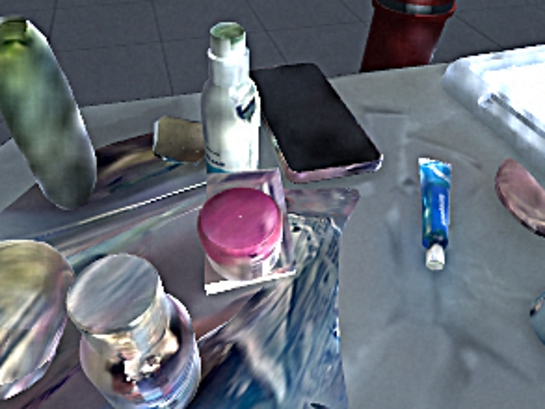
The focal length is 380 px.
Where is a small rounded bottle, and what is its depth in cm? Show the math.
Location: (155, 346)
Opposite edges: (80, 353), (191, 325)
Apparent size = sqrt((191 - 80)**2 + (353 - 325)**2) = 114 px
Actual size ~ 4.4 cm
Distance from the camera = focal length * actual size / apparent size = 380 * 4.4 / 114 = 14.7 cm
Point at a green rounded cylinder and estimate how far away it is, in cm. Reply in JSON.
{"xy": [25, 62], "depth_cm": 20.6}
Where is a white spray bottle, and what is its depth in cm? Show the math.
Location: (235, 138)
Opposite edges: (201, 98), (258, 98)
Apparent size = 258 - 201 = 57 px
Actual size ~ 3.5 cm
Distance from the camera = focal length * actual size / apparent size = 380 * 3.5 / 57 = 23.3 cm
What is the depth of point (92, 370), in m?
0.15
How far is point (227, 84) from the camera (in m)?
0.23
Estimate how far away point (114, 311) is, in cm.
12.8
